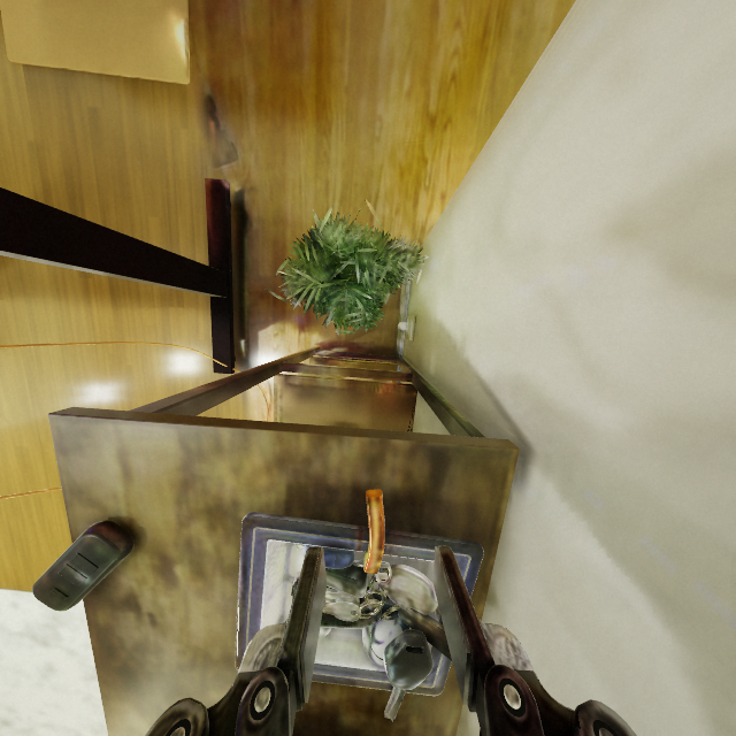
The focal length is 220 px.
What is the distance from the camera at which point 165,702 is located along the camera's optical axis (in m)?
0.216

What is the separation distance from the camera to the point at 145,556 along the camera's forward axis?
18.5 cm

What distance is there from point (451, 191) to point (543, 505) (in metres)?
0.997

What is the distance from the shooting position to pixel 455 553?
15.1 centimetres

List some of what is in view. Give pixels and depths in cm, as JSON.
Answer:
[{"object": "dark elongated rounded gadget", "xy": [93, 545], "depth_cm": 16.7}, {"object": "small palm", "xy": [322, 267], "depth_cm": 48.6}, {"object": "dark grey car key", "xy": [409, 672], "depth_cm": 15.6}]

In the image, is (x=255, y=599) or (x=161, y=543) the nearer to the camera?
(x=255, y=599)

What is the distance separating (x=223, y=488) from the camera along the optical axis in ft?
0.567

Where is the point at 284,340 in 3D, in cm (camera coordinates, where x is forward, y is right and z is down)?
(90.5, -33.8, -11.0)

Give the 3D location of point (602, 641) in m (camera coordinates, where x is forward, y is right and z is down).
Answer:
(0.106, 0.111, 0.129)

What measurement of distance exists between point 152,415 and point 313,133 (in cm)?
104.2

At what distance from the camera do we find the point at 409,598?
0.539 ft

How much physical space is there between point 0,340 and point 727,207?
1837mm

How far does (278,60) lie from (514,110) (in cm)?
102.9

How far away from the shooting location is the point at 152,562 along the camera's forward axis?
0.186m

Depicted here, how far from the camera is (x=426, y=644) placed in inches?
6.10

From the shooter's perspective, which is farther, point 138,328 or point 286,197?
point 138,328

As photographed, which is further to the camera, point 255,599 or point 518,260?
point 518,260

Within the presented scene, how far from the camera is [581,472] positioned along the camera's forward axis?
12.2cm
